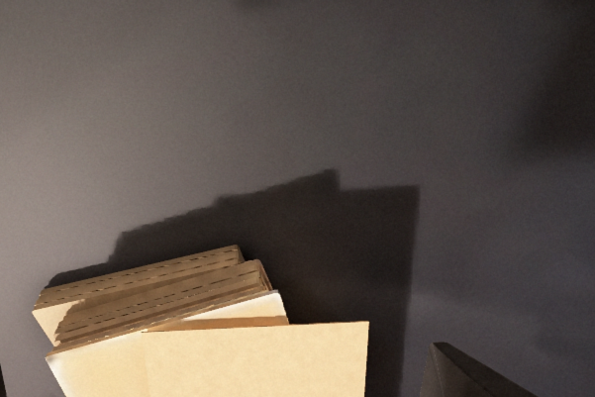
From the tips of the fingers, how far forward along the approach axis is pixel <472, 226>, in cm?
Around 9.4cm forward.
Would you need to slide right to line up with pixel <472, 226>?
yes
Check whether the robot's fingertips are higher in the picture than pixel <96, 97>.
No.
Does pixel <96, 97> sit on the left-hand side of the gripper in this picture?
yes
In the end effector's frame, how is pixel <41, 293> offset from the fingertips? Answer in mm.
You'd move 60mm left, 46mm down and 91mm forward.
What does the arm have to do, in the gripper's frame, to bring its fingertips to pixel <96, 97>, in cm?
Shift 3.5cm left, 2.2cm up and 9.4cm forward.
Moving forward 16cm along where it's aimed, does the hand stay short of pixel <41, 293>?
no
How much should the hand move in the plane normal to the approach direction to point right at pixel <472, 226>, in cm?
The gripper should go 8.4cm right and 2.2cm down.
